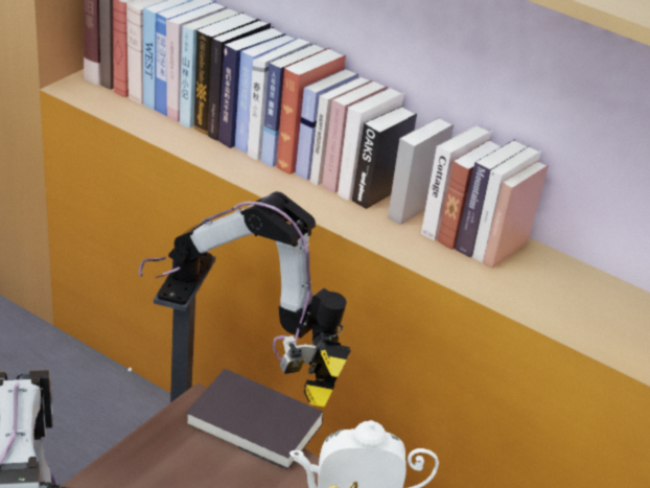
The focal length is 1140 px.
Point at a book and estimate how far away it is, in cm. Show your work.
Position in the image: (222, 416)
Endpoints: (201, 395), (308, 442)
Span in pixels = sqrt((308 - 201)^2 + (442 - 395)^2) = 117 px
Actual span ≈ 24.3 cm
Depth = focal length * actual span / span in pixels = 1140 * 24.3 / 117 = 236.8 cm
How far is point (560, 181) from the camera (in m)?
2.568
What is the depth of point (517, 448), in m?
2.622
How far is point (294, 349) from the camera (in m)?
2.429
